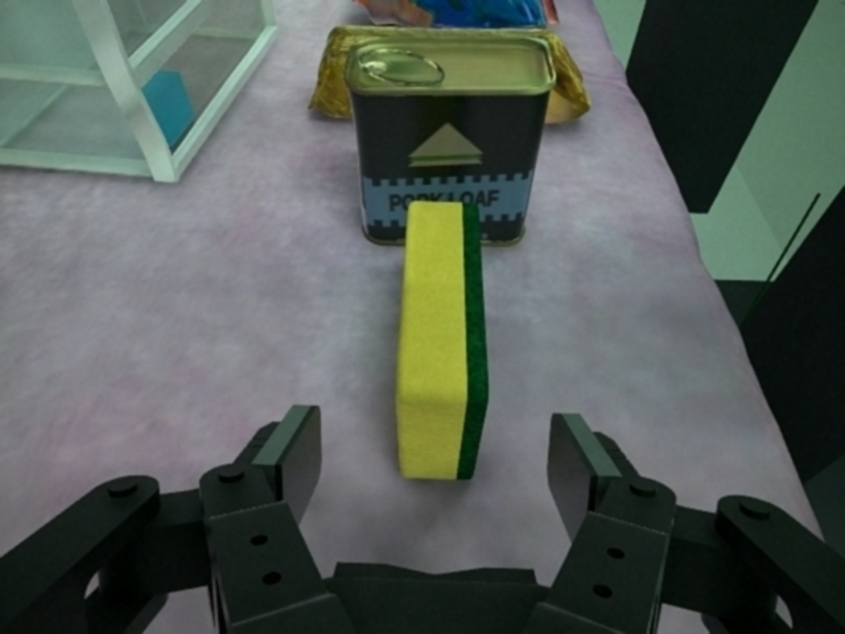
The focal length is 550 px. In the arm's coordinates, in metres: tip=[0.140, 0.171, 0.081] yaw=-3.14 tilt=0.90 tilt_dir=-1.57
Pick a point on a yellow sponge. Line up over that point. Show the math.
Yellow sponge: at (427, 342)
Spot straight below the gripper: (431, 525)
Error right in the image ≈ -0.003 m
Error up in the image ≈ 0.037 m
Image right, in the arm's axes = (cos(yaw), sin(yaw)) = (cos(-3.14), sin(-3.14)) = (-1.000, -0.002)
Image up, in the arm's axes = (-sin(yaw), cos(yaw)) = (0.002, -1.000)
Move = error right × image right + error up × image up = -0.003 × (-1.000, -0.002) + 0.037 × (0.002, -1.000) = (0.003, -0.037) m
Goal = tip + move = (0.140, 0.171) + (0.003, -0.037) = (0.143, 0.134) m
Distance to move = √(0.003² + (-0.037)²) = 0.037 m
Lined up to begin with (within 0.02 m)? 0.037 ≥ 0.02, so no
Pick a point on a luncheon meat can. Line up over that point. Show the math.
Luncheon meat can: at (462, 151)
Spot straight below the gripper: (431, 525)
Error right in the image ≈ 0.010 m
Error up in the image ≈ 0.154 m
Image right, in the arm's axes = (cos(yaw), sin(yaw)) = (cos(-3.14), sin(-3.14)) = (-1.000, -0.002)
Image up, in the arm's axes = (-sin(yaw), cos(yaw)) = (0.002, -1.000)
Move = error right × image right + error up × image up = 0.010 × (-1.000, -0.002) + 0.154 × (0.002, -1.000) = (-0.010, -0.154) m
Goal = tip + move = (0.140, 0.171) + (-0.010, -0.154) = (0.130, 0.017) m
Distance to move = √((-0.010)² + (-0.154)²) = 0.154 m
Lined up to begin with (within 0.02 m)? 0.154 ≥ 0.02, so no
